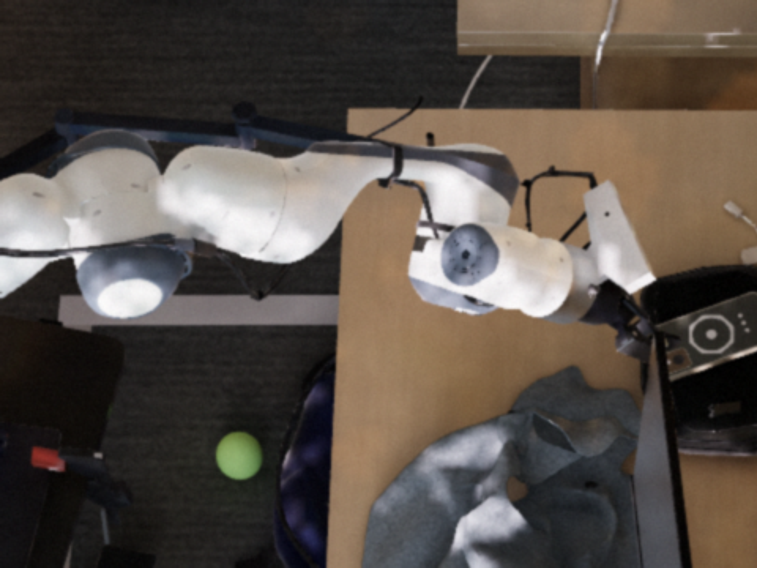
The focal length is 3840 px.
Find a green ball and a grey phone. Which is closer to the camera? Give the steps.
Green ball: pixel (242, 452), depth ≈ 530.4 cm
Grey phone: pixel (742, 322), depth ≈ 453.0 cm
Depths: 453.0 < 530.4
Answer: grey phone
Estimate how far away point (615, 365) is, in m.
4.601
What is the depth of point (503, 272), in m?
4.154
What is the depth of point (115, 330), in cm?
548.0
